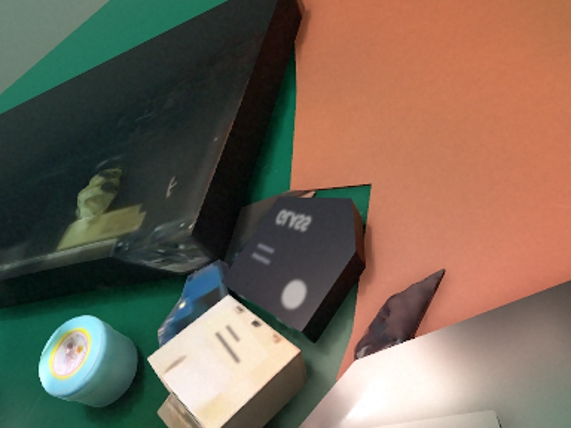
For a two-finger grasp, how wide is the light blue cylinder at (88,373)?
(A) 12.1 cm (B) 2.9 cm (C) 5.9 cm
(C)
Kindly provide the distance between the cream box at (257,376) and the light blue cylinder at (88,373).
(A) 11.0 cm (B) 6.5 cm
(A)
